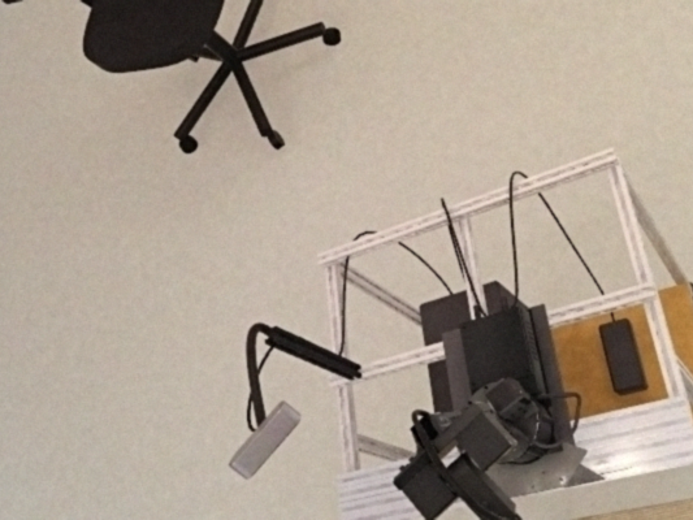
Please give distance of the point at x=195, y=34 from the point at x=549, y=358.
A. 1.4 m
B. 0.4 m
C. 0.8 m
A
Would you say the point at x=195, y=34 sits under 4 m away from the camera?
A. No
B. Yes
B
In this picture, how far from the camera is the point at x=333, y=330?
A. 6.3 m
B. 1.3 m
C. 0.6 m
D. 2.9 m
B
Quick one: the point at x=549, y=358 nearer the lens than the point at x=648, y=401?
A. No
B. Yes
B
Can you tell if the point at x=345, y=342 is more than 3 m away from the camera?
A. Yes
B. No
B
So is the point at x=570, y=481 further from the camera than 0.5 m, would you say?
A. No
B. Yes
B
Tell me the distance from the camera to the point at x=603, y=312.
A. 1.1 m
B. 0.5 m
A
